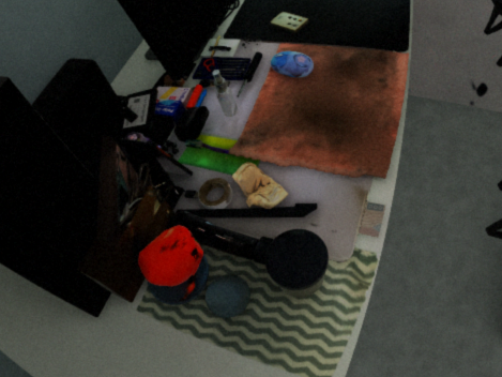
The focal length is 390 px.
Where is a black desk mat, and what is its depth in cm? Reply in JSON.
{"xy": [332, 13], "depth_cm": 86.7}
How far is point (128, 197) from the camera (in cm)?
56.4
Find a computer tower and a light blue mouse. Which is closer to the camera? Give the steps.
Computer tower: at (43, 222), depth ≈ 47.2 cm
Light blue mouse: at (288, 61), depth ≈ 76.1 cm
Depths: 47.2 < 76.1
Closer: computer tower
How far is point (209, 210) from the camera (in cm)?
64.5
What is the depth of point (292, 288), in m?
0.46
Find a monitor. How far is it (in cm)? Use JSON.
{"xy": [180, 5], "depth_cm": 76.8}
